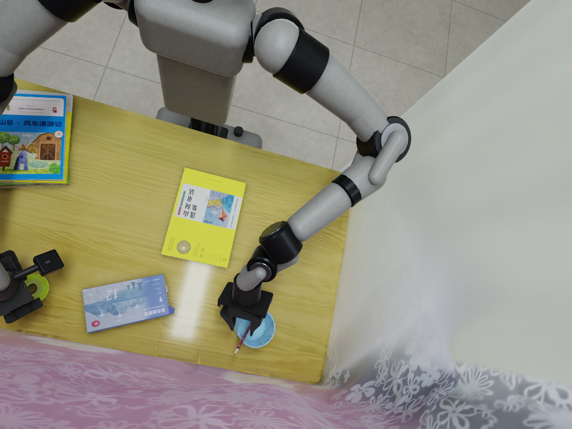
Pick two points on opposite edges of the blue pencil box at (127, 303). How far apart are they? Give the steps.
Physical size ≈ 10.3 cm
Edges: (123, 281), (131, 323)
Size in pixels = sqrt((131 - 123)^2 + (323 - 281)^2) = 43 px
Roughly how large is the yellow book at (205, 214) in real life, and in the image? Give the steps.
Physical size ≈ 24.0 cm
Edges: (194, 261), (215, 175)
Size in pixels = sqrt((215 - 194)^2 + (261 - 175)^2) = 89 px
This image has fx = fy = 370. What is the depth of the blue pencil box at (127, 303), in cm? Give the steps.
Depth = focal length * physical size / size in pixels = 370 * 10.3 / 43 = 88.6 cm
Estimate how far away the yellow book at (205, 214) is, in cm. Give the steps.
Depth = focal length * physical size / size in pixels = 370 * 24.0 / 89 = 99.8 cm
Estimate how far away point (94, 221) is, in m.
0.929
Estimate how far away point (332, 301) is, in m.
1.027
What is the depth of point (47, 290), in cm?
86.4
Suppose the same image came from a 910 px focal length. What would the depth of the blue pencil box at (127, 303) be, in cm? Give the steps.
Depth = focal length * physical size / size in pixels = 910 * 10.3 / 43 = 218.0 cm
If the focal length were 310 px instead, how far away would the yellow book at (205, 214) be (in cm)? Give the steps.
Depth = focal length * physical size / size in pixels = 310 * 24.0 / 89 = 83.6 cm
